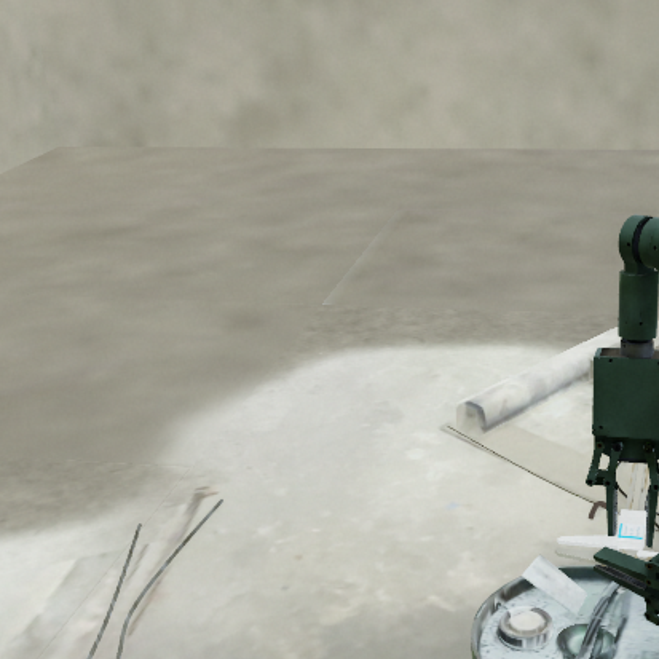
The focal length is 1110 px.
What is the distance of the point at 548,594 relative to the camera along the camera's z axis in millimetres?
1391

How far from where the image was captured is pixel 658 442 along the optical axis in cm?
121.1

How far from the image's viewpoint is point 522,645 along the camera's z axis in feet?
4.315

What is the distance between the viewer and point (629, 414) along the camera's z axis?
120.6cm
